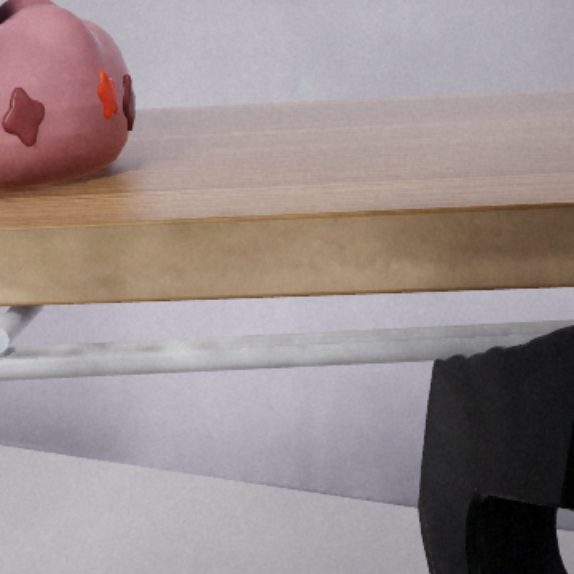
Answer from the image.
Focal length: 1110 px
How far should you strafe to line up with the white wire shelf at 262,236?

right: 13 mm

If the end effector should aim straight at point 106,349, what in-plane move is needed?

left: 5 mm, up: 1 mm

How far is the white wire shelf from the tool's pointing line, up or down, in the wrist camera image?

up: 13 mm

